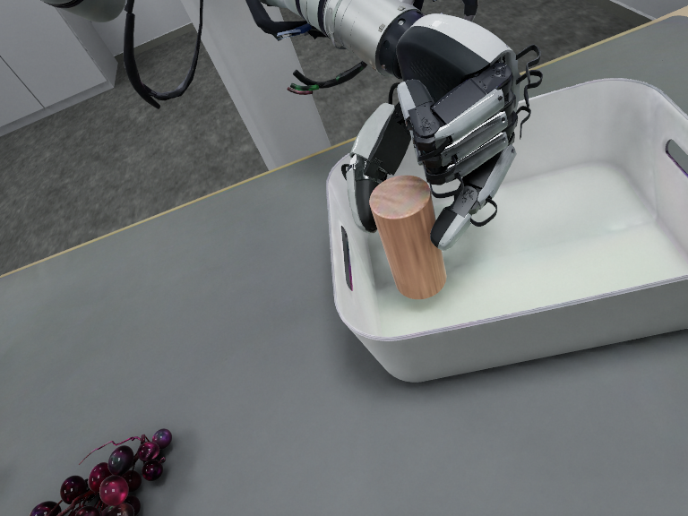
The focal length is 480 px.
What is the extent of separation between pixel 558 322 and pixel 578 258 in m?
0.126

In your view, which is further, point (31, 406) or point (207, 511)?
point (31, 406)

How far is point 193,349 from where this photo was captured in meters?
0.477

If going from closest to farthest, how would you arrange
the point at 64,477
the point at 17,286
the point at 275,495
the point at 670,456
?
the point at 670,456 < the point at 275,495 < the point at 64,477 < the point at 17,286

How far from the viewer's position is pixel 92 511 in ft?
1.137

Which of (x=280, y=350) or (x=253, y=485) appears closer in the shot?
(x=253, y=485)

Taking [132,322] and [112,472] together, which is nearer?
[112,472]

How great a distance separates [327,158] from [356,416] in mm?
350

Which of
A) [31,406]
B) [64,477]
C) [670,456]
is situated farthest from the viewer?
[31,406]

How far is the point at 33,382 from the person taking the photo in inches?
20.12

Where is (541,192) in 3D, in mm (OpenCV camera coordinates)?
(196, -65, 475)

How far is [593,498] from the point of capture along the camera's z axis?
0.303 metres

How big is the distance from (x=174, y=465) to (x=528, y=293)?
33.2 cm

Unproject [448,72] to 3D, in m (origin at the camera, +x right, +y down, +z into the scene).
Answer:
(0.069, -0.123, 0.316)

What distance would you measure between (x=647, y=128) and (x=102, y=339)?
1.882ft

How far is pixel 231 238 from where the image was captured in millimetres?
571

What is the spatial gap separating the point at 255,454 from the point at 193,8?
2.481 ft

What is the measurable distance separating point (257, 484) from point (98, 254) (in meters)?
0.405

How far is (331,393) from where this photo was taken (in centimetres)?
40.2

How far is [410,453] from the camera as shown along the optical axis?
13.88 inches

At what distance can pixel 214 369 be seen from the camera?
45.4 cm

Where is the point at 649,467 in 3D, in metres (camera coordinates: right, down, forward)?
(0.195, 0.133, 0.305)

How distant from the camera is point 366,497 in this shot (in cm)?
34.2
